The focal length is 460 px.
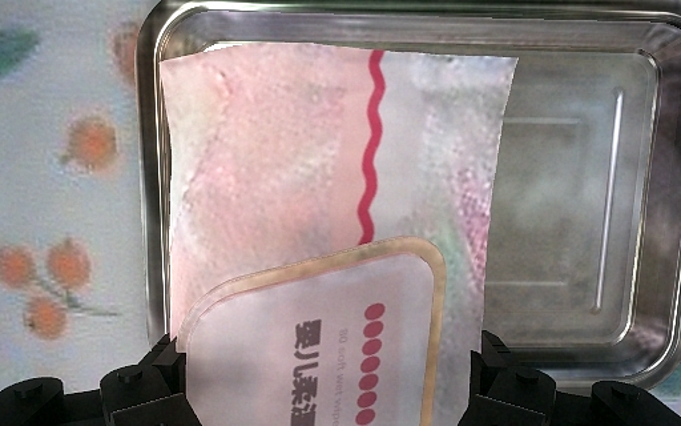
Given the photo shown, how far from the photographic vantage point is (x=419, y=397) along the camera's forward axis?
4.52 inches

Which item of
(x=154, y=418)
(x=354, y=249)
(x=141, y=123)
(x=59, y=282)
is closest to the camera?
(x=154, y=418)

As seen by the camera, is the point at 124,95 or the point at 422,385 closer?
the point at 422,385

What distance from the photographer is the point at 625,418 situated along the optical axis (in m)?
0.087

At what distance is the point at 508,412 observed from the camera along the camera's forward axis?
8.0 cm

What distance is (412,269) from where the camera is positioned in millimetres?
110

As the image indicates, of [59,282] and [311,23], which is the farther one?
[59,282]

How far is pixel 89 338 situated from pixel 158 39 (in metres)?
0.146

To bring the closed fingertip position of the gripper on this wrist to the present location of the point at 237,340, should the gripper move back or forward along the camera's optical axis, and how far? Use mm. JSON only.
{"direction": "back", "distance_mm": 37}

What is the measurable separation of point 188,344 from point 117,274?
0.130 meters

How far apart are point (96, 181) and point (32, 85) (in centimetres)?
5.0

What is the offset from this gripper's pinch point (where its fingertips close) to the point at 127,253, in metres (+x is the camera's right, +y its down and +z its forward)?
(-0.100, -0.022, 0.071)

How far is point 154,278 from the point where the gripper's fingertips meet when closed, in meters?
0.098

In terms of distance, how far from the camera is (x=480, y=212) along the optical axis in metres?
0.115

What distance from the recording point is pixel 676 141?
8.19 inches

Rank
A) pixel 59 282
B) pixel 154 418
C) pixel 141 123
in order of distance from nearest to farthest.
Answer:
pixel 154 418 → pixel 141 123 → pixel 59 282

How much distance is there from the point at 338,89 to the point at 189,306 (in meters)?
0.068

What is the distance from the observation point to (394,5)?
0.620 feet

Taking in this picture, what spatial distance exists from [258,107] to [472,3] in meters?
0.120

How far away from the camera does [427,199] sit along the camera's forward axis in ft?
0.369

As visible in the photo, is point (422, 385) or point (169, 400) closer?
point (169, 400)

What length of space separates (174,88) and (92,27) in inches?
4.75

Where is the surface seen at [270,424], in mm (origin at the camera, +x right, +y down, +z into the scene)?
(-18, 53, 115)

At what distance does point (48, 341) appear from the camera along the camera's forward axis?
0.737 feet

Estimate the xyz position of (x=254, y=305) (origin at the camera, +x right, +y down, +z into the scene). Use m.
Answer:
(-0.021, 0.022, 0.110)

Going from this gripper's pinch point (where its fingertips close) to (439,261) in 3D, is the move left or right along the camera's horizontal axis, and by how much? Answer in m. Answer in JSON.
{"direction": "right", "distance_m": 0.027}

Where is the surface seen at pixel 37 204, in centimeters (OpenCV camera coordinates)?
(-14.2, -0.4, 21.5)
